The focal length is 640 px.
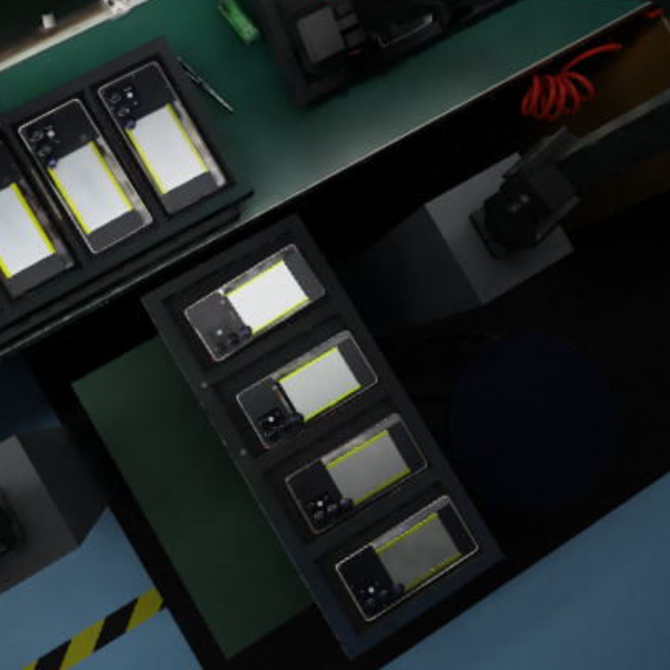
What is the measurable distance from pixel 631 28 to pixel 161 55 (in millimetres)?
783

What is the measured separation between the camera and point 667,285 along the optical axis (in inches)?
67.52

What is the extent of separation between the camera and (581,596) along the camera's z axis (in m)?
1.577

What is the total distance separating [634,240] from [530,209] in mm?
1158

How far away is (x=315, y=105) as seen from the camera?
0.828m

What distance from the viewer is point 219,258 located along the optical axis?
2.600 ft

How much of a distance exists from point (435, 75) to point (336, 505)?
567mm

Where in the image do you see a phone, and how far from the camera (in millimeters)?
(169, 128), 728 millimeters

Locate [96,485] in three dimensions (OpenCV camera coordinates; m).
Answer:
(-0.365, 0.230, 0.936)

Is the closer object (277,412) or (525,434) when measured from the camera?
(277,412)

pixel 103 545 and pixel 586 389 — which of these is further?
pixel 103 545

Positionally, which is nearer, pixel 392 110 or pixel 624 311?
pixel 392 110

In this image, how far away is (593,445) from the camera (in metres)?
1.130

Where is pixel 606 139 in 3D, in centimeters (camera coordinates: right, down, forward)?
(22.3, -16.3, 57.9)

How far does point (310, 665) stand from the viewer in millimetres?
1401

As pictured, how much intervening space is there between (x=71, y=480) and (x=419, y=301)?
0.541 m

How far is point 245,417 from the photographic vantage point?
2.564 ft

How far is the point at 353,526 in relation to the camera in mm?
778
